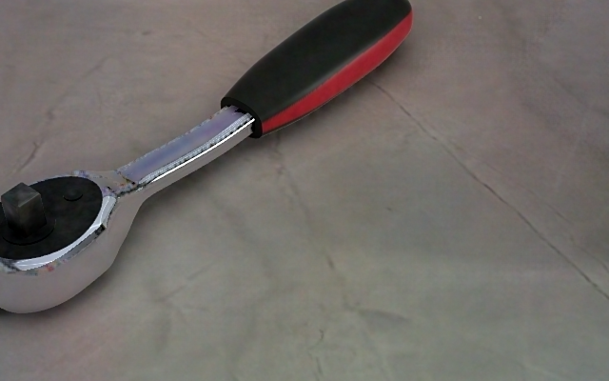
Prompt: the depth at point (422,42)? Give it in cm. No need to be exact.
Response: About 35 cm.

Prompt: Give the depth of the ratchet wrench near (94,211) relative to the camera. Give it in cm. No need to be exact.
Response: About 26 cm.

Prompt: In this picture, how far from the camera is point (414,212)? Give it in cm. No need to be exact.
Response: About 29 cm.

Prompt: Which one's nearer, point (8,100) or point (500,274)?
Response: Point (500,274).

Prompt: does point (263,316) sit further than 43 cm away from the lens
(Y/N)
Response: N.

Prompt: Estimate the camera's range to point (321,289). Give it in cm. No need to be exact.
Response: About 27 cm.

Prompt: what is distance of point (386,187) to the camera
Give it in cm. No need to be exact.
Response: About 30 cm.

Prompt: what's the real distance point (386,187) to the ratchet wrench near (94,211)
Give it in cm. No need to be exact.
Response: About 7 cm.

